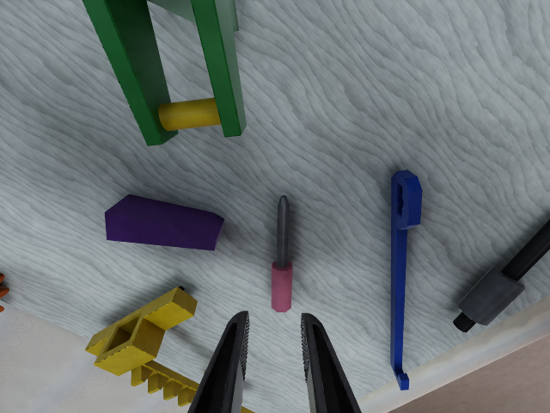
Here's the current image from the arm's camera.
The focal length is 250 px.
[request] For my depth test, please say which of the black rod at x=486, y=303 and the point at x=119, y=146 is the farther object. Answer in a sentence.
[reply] That's the black rod at x=486, y=303.
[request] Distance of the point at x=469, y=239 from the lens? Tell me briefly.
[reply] About 5.9 inches.
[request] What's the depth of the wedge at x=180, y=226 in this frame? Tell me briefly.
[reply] Around 4.9 inches.
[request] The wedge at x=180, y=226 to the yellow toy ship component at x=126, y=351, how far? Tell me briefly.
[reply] roughly 3.3 inches
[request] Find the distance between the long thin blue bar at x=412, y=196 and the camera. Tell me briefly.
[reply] Estimated at 4.5 inches.
